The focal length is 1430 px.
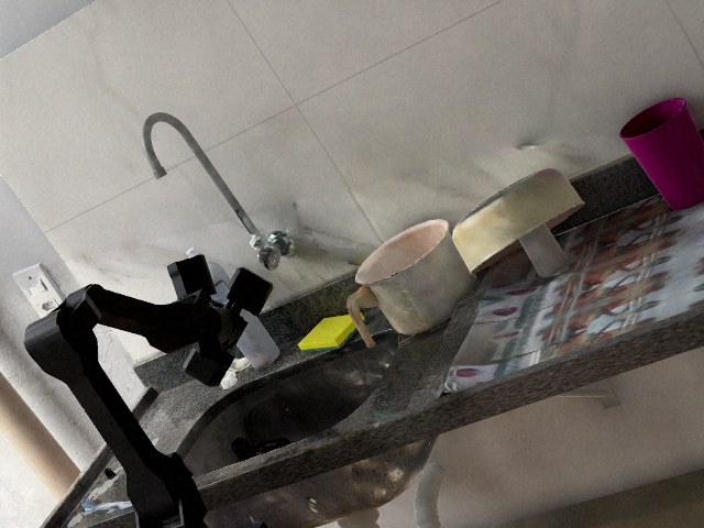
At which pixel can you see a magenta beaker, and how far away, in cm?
[674, 160], 198.5 cm

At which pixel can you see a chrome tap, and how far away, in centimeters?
(282, 243), 240.4 centimeters

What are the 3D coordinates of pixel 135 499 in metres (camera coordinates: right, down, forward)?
(-0.287, 0.313, 1.894)

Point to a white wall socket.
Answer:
(29, 279)

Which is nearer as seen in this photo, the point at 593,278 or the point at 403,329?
the point at 593,278

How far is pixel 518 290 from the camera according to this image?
82.79 inches

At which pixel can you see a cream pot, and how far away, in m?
(407, 294), 2.158 m

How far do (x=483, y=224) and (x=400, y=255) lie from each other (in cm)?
27.7

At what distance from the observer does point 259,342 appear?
2449 millimetres

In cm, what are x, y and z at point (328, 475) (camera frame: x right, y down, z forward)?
(-3.5, 31.3, 211.2)

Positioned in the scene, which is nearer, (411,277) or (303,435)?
(411,277)

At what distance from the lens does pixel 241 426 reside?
2.485 metres

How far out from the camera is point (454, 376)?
1940 millimetres

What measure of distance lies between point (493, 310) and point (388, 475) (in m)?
0.290

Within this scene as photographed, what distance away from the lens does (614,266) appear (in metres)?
1.996

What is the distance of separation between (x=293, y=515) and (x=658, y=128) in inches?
31.36

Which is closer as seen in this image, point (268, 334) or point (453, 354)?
point (453, 354)

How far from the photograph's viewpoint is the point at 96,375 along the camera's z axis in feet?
6.080

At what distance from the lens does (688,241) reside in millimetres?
1930

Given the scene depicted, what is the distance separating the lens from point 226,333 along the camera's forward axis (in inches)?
83.75

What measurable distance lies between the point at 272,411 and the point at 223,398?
0.088 metres
